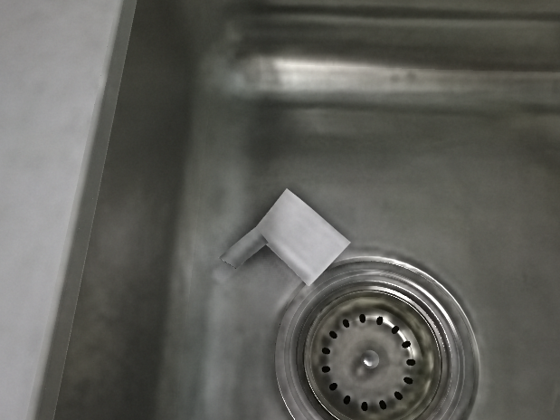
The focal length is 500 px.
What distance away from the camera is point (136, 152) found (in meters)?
0.206

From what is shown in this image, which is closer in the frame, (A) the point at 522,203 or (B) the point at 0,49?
(B) the point at 0,49

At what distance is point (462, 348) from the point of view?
27.4 cm

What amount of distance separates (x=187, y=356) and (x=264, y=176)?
11.9cm

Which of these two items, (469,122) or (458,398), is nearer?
(458,398)

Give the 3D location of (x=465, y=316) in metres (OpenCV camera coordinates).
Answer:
(0.107, 0.061, 0.280)

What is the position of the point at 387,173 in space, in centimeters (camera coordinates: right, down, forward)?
(6.9, -2.3, 31.7)

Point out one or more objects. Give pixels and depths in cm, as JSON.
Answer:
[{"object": "small white block", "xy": [322, 247], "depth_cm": 29.1}, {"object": "sink drain strainer", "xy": [351, 355], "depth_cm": 30.1}]

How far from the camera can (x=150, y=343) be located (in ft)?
0.771

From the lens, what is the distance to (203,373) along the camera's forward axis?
264 mm

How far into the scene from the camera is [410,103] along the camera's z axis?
1.097ft

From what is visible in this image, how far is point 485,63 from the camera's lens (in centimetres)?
32.9

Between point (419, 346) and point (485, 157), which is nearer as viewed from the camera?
point (419, 346)

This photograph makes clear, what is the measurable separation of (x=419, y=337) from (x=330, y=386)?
6.2 centimetres

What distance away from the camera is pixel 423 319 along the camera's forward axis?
28.8 cm

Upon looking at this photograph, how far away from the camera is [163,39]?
0.800 feet

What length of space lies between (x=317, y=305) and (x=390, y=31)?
0.586 ft
